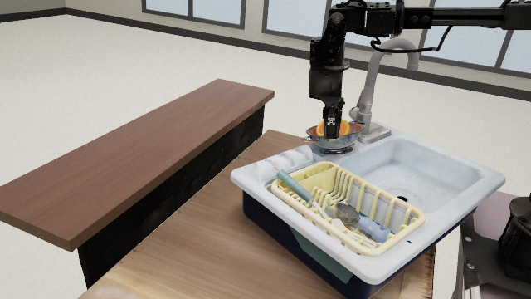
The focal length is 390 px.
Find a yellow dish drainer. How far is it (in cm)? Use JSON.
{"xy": [319, 181], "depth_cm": 59.3}
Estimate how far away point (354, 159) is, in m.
0.68
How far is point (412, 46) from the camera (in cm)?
67.3
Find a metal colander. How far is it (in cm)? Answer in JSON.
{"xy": [331, 144], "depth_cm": 64.4}
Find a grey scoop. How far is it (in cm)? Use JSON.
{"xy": [348, 213], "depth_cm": 58.0}
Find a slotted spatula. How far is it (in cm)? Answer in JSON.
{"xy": [302, 190], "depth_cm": 53.9}
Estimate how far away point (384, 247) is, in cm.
45.3
